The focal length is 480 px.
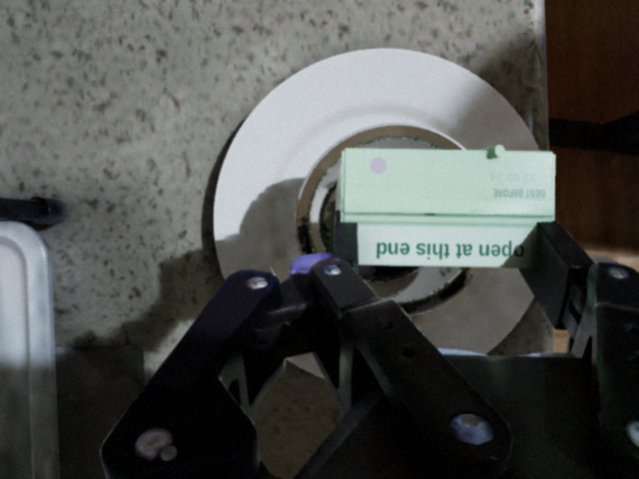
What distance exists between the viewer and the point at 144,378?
0.336 m

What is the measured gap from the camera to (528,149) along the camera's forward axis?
0.308 m

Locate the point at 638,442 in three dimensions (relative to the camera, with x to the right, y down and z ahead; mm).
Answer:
(46, 29, 69)

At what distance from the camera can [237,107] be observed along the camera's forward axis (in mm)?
333

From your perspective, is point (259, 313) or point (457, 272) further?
point (457, 272)

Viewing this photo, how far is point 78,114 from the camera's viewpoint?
13.23 inches

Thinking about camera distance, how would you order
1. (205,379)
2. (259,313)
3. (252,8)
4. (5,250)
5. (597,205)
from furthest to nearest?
(597,205)
(252,8)
(5,250)
(259,313)
(205,379)

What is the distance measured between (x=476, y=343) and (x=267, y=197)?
0.556ft

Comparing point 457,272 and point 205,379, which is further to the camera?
point 457,272

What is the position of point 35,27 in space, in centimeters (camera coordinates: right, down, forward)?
(-20.0, -14.9, 33.6)

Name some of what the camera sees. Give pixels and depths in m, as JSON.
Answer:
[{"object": "green juice box", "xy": [497, 189], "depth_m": 0.149}]

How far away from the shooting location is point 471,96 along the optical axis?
31.0 centimetres

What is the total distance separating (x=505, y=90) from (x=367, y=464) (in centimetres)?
31.3

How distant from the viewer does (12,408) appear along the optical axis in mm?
299

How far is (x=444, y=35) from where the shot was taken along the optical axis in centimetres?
32.9

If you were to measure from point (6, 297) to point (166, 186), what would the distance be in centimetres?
12.1

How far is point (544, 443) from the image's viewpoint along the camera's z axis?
0.253 ft

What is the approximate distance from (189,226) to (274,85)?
0.377 ft
